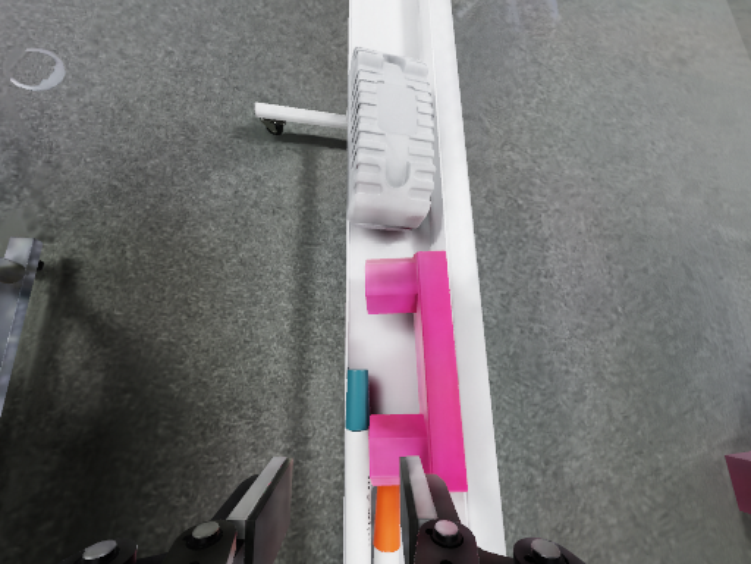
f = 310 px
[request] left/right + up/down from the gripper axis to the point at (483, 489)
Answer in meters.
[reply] right by 0.078, then down by 0.046
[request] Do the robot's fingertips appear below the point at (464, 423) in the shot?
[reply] yes
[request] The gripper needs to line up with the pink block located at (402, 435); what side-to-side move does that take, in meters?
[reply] right by 0.026
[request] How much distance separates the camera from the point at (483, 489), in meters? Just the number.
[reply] 0.194
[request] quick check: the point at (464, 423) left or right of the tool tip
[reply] right
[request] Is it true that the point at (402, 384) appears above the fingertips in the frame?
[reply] yes
